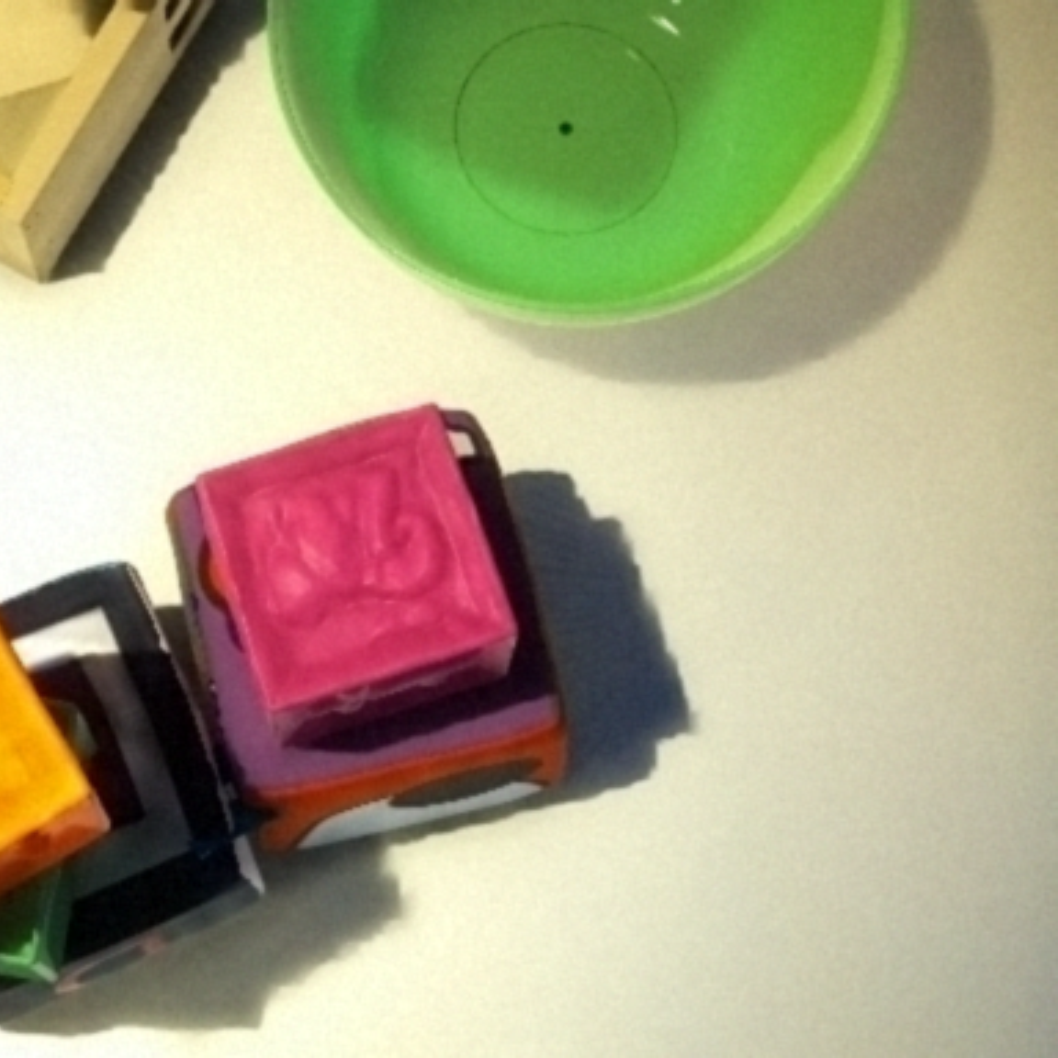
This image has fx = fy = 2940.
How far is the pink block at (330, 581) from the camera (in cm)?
60.8
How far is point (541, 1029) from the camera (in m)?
0.720
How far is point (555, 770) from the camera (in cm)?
70.2
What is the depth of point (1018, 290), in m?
0.761
